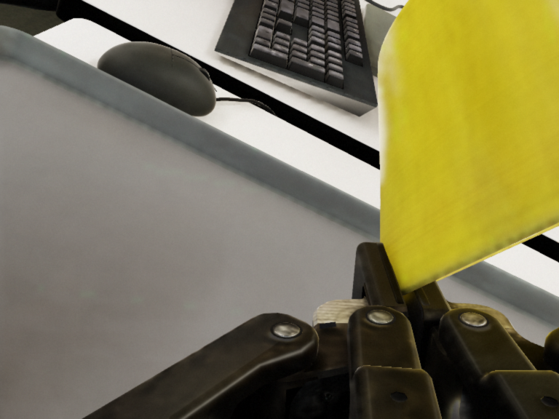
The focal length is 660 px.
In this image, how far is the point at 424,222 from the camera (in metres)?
0.136

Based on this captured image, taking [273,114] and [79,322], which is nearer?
[79,322]

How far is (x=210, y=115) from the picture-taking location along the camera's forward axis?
0.567m

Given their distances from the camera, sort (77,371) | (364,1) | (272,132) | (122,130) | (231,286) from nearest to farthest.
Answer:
(77,371)
(231,286)
(122,130)
(272,132)
(364,1)

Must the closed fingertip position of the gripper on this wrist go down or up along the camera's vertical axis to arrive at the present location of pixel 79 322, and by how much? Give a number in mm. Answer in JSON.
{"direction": "down", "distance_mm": 39}

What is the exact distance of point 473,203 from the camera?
0.122 metres

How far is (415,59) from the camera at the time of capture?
148mm

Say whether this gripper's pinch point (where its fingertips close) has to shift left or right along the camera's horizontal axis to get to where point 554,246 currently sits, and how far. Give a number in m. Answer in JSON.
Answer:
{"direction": "right", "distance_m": 0.243}

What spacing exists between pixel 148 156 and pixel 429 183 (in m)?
0.359

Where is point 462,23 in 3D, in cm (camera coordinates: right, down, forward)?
(3.7, -3.8, 13.4)

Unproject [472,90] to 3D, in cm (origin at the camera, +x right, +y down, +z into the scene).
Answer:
(3.8, -2.3, 12.8)

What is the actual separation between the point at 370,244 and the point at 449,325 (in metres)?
0.044

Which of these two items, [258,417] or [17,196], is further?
[17,196]

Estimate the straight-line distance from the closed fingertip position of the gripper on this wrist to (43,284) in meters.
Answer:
0.224

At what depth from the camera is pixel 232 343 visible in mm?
114

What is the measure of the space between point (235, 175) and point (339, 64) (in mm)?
238

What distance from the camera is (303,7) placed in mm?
805

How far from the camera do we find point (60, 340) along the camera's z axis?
31.4 centimetres

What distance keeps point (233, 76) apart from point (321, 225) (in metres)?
0.203

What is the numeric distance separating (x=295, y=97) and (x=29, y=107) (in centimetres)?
27.1

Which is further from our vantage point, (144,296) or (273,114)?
(273,114)

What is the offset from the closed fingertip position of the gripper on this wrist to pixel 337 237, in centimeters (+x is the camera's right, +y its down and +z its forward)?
(1.6, 0.3, 32.2)

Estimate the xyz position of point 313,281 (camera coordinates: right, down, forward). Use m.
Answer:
(0.023, 0.048, 0.437)

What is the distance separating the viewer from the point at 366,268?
0.498ft

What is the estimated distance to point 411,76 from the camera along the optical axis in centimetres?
14.9

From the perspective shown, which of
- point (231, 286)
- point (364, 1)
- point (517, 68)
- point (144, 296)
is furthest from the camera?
point (364, 1)

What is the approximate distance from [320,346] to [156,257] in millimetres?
277
